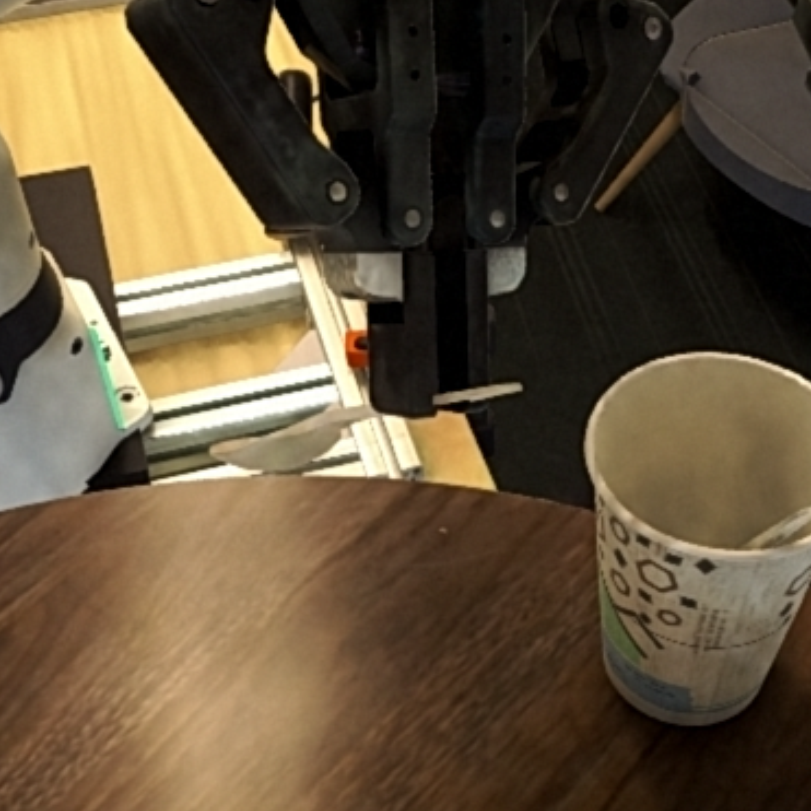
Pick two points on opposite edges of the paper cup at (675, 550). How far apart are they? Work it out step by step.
True size ~ 12.7 cm
Edge pixels: (609, 675), (775, 365)
Apparent size = sqrt((775 - 609)**2 + (675 - 365)**2) = 352 px
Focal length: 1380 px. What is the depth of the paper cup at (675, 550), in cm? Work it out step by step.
Depth = focal length * true size / apparent size = 1380 * 12.7 / 352 = 49.8 cm
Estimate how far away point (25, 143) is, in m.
1.187
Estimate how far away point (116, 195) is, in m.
1.133
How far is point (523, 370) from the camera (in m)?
2.123
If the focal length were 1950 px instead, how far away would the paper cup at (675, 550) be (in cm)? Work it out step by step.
Depth = focal length * true size / apparent size = 1950 * 12.7 / 352 = 70.4 cm
